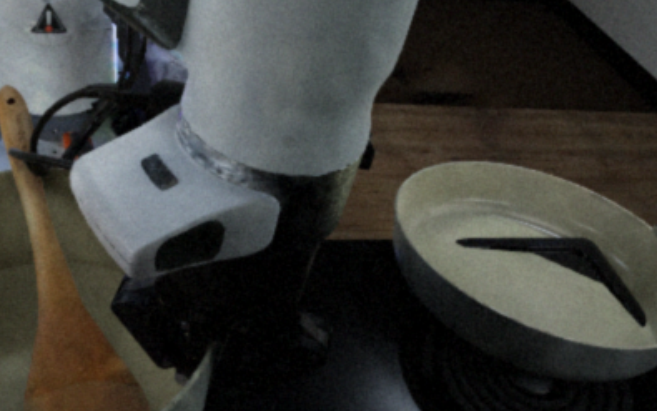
What's the distance to the pan near (444, 202) from the camera position?
(A) 0.81 meters (B) 0.36 meters (C) 0.54 meters
Answer: (A) 0.81 meters
Along the camera's viewing axis, how much farther is the wooden spatula near (74, 341) than the surface at (130, 173)?
(A) 0.18 meters (B) 0.08 meters
Answer: (A) 0.18 meters
Which is closer to the camera if you compare the surface at (20, 103) and the surface at (88, 187)?
(A) the surface at (20, 103) (B) the surface at (88, 187)
Answer: (B) the surface at (88, 187)
Range to the surface at (401, 295)?
(A) 0.70 meters (B) 0.34 meters
Answer: (A) 0.70 meters
Identify whichever of the surface at (69, 298) and the surface at (57, 137) lies farther from the camera.
(A) the surface at (57, 137) (B) the surface at (69, 298)
Answer: (A) the surface at (57, 137)
Let me check the distance from the pan near (444, 202) to the surface at (88, 187).
(A) 1.23 meters (B) 0.56 meters (C) 2.69 meters (D) 0.26 meters
Answer: (B) 0.56 meters
Tell me the distance from the viewpoint to the surface at (54, 355).
(A) 0.10 meters (B) 0.47 meters (C) 0.22 meters
Answer: (B) 0.47 meters
Checking: how far is the wooden spatula near (74, 341) from the surface at (401, 295)?
(A) 0.33 meters (B) 0.18 meters (C) 0.10 meters (D) 0.59 meters
Answer: (A) 0.33 meters
